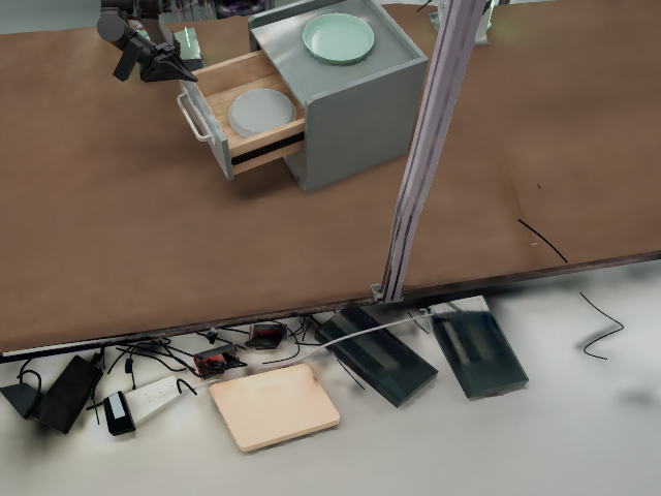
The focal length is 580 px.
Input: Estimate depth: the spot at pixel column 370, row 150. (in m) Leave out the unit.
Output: 1.65
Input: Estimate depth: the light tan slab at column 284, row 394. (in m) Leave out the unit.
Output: 1.32
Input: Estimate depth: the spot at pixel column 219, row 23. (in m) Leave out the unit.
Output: 2.05
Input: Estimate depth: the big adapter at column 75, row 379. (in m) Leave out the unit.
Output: 1.33
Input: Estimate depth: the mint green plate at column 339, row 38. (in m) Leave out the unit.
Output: 1.53
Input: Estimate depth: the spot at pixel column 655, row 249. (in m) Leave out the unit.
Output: 1.61
